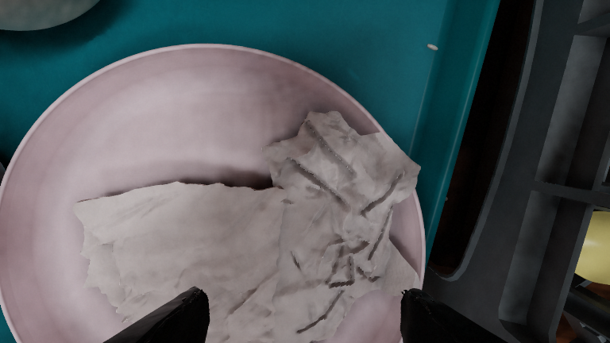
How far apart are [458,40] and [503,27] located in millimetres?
33

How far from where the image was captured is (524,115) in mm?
111

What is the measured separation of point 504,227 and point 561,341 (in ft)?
0.407

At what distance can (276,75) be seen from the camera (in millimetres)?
130

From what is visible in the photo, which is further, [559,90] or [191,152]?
[191,152]

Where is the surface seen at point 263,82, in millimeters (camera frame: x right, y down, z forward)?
(-19, -41, 136)

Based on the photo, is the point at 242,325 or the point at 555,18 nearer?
the point at 555,18

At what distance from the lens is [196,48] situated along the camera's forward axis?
0.380 ft

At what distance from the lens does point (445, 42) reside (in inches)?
5.58

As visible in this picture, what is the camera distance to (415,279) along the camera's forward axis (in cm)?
13.3

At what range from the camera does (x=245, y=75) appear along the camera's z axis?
13.4 centimetres

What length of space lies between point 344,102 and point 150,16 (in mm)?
98

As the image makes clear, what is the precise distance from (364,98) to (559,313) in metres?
0.110

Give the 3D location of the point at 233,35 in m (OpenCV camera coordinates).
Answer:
(-0.034, -0.064, 0.138)

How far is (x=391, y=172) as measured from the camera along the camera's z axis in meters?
0.124

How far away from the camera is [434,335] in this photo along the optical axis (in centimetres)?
6.3
